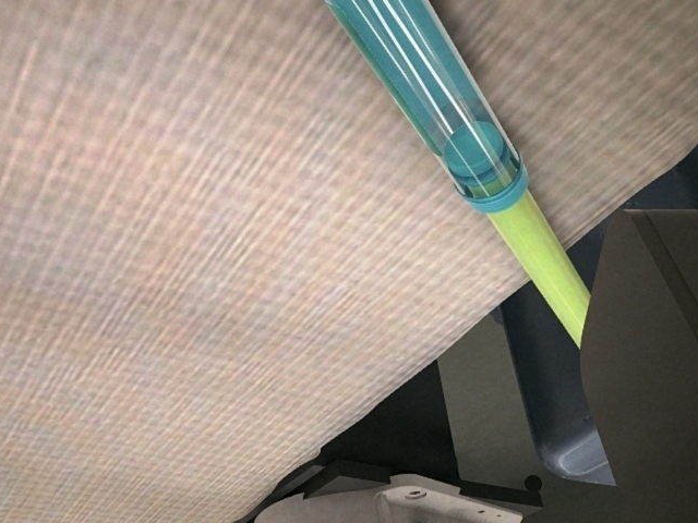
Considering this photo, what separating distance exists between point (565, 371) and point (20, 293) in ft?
1.210

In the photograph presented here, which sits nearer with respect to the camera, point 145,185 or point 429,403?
point 145,185

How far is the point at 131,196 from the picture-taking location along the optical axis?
355 millimetres

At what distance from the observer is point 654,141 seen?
36.3 centimetres

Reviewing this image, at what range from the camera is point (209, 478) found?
60.8 centimetres

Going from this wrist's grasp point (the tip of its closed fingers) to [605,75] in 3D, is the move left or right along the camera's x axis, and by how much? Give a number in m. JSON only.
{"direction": "right", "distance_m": 0.106}

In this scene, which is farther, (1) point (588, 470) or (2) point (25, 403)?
(1) point (588, 470)

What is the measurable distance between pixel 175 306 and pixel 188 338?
0.031 metres

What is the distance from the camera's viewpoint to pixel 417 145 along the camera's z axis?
34.9 centimetres

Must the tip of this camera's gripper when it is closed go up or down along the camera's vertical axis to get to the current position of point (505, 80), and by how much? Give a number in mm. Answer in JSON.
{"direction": "up", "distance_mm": 72}

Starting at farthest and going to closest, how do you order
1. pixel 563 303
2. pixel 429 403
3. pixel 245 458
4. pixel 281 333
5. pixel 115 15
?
pixel 429 403, pixel 245 458, pixel 281 333, pixel 563 303, pixel 115 15

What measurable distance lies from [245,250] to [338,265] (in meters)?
0.047

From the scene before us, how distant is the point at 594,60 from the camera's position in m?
0.322

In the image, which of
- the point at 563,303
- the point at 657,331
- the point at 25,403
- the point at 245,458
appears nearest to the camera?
the point at 657,331

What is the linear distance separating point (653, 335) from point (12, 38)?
26.7 cm

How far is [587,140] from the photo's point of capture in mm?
358

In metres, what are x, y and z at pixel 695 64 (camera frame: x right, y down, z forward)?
(0.132, -0.075, 0.330)

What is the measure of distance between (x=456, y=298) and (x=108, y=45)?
9.01 inches

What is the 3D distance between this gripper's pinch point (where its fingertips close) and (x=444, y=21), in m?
0.236

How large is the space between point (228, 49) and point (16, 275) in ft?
0.541

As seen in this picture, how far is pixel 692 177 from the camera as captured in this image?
0.551 metres

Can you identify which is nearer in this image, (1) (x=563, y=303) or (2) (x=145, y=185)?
(2) (x=145, y=185)

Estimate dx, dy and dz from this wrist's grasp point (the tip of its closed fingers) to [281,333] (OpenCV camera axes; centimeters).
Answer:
(-2.8, 3.6, 37.4)

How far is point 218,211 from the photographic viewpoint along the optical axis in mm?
369

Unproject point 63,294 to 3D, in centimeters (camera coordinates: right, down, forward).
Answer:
(-13.7, 1.6, 40.6)

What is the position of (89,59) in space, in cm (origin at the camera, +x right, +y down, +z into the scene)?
(-9.0, -7.0, 29.4)

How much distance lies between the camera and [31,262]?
0.383 meters
